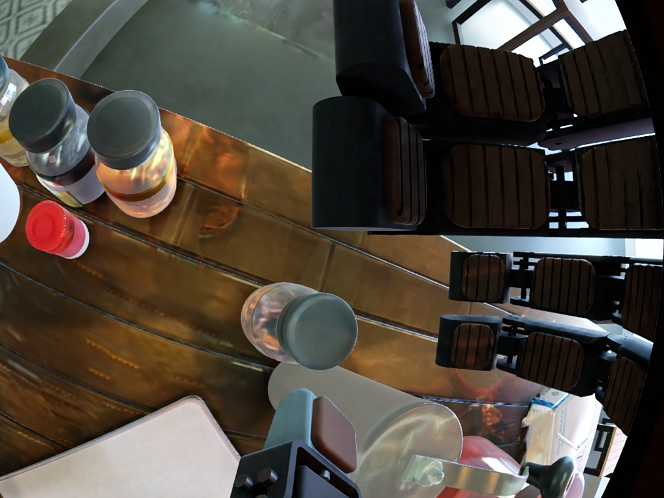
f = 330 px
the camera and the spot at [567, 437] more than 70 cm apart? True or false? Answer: False.
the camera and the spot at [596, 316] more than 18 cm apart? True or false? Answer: False.
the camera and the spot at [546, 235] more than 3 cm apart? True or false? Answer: True.
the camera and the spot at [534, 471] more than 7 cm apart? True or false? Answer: True.
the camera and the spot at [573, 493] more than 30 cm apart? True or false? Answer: False.
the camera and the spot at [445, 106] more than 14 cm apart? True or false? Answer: False.
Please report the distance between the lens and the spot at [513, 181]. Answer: 6.1 cm.
